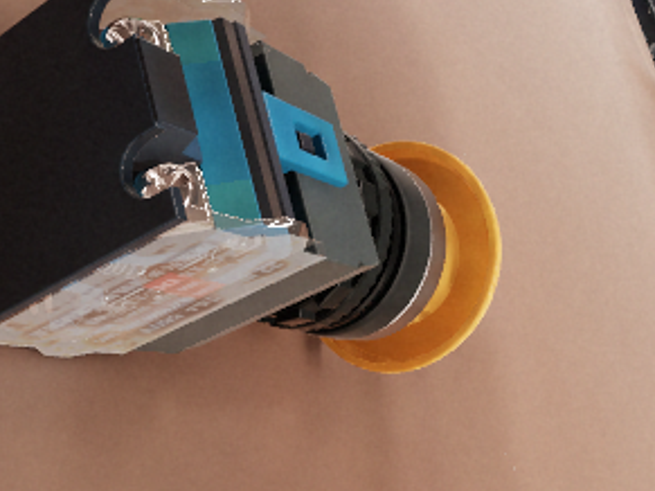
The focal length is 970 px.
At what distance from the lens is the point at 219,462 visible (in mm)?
137

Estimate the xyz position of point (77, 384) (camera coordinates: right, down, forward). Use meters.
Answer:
(-0.031, 0.017, 0.121)

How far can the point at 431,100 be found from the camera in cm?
27.7

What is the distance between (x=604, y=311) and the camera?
354 mm

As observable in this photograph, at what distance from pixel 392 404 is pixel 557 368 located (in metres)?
0.11

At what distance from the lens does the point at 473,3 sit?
0.36 meters

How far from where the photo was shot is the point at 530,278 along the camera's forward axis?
0.29 metres

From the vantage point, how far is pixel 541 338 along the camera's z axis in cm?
28.0

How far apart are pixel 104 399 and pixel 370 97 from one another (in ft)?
0.44

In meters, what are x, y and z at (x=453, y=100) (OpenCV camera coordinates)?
(0.038, -0.043, 0.295)

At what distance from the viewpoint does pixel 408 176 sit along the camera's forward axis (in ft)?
0.48

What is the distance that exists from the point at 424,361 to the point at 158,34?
0.07m

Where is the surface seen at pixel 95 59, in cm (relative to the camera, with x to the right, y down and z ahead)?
(-2.2, -1.8, 10.0)

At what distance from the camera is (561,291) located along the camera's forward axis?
0.32 m

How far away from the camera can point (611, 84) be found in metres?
0.56
